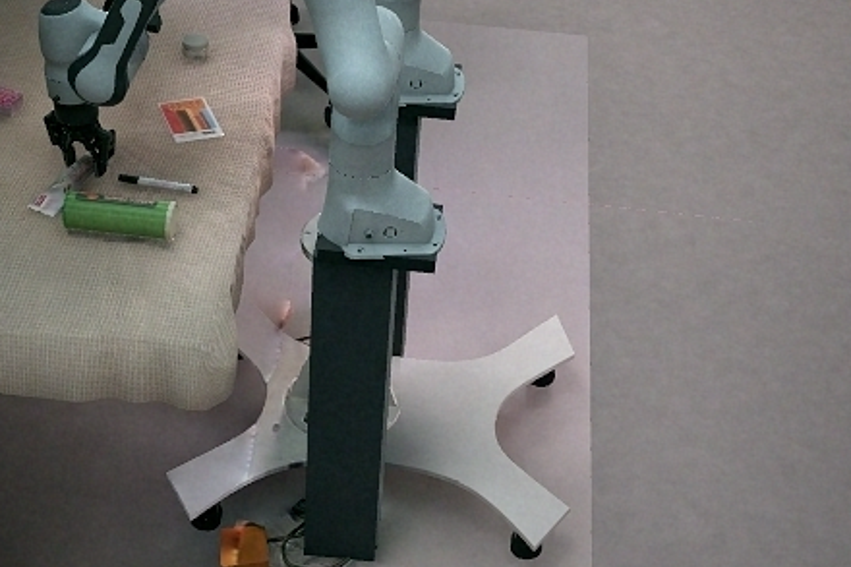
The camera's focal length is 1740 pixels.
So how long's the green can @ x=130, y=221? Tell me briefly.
The longest measurement of the green can @ x=130, y=221 is around 0.17 m.

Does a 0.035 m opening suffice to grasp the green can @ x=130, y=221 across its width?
nope

